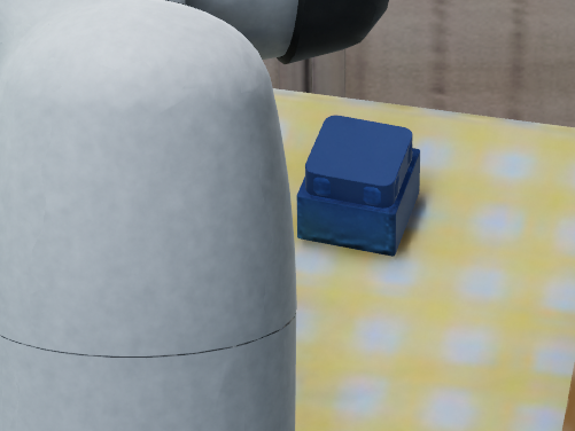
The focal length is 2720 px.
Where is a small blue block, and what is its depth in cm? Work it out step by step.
Location: (372, 205)
Edge pixels: (347, 247), (371, 121)
Size in the image = √((371 - 347)² + (247 - 121)²) = 128 px
Physical size ≈ 8.1 cm
Distance from the camera = focal length · physical size / size in the image = 2720 · 8.1 / 128 = 172.1 cm
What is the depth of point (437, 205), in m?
1.76
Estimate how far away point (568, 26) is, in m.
2.23
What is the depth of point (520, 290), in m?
1.70
